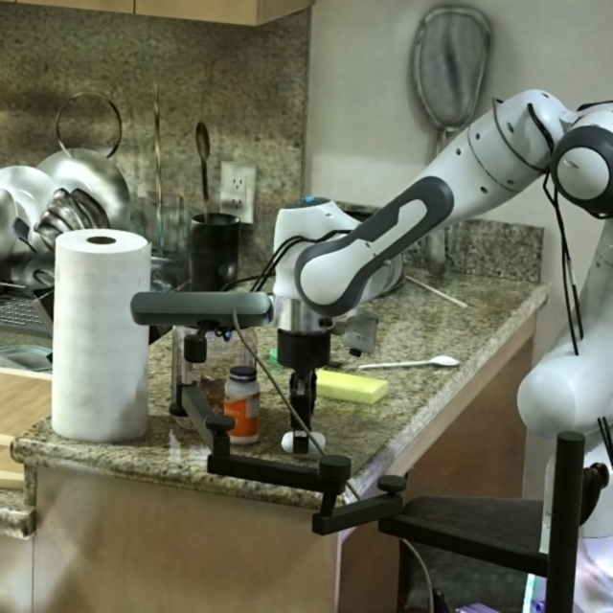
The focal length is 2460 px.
**Looking at this photo, what's the depth of the yellow sponge at (x=350, y=385)? Tell me briefly.**
The estimated depth of the yellow sponge at (x=350, y=385) from the camera is 3.73m.

**Looking at this photo, what's the depth of the white paper towel roll at (x=82, y=365)? Tell me briefly.**
The estimated depth of the white paper towel roll at (x=82, y=365) from the camera is 3.46m.

**Looking at this photo, what's the depth of the white plastic spoon at (x=445, y=359)? Tell me briefly.**
The estimated depth of the white plastic spoon at (x=445, y=359) from the camera is 3.92m.

**Looking at this photo, what's the depth of the grey long handled utensil at (x=457, y=40)? Tell me briefly.**
The estimated depth of the grey long handled utensil at (x=457, y=40) from the camera is 4.38m.

**Looking at this photo, what's the depth of the point at (x=261, y=408)? Tell me briefly.**
The estimated depth of the point at (x=261, y=408) from the camera is 3.67m.

